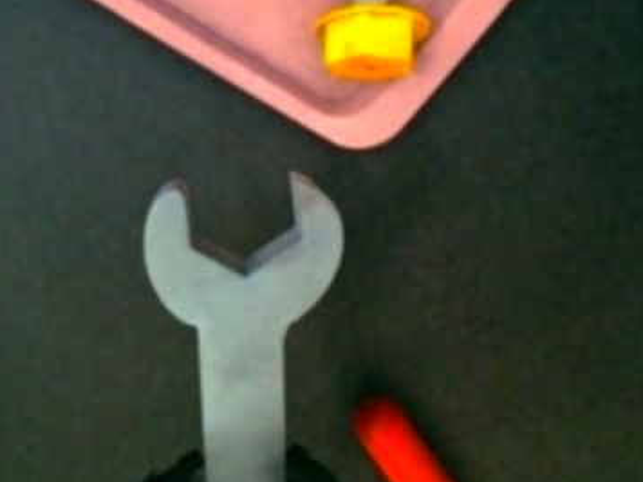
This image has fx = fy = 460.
> Could you estimate how far the toy wrench seen at [237, 291] is from the camera, in centimetres?
10.4
> The spot at [168, 206] is how far from the camera, in centimetres?
9.3
> Measure how far the toy wrench seen at [237, 291] and the yellow toy bolt seen at [387, 40] are from each other. Use centimetres.
7.8
> In this image, is the spot at [503, 152] over 7.9 cm away from the camera? Yes or no?
Yes.
> I need the actual distance from the toy screwdriver seen at [428, 481] to the spot at [503, 152], not the on-screen one. Use centimetres.
12.7
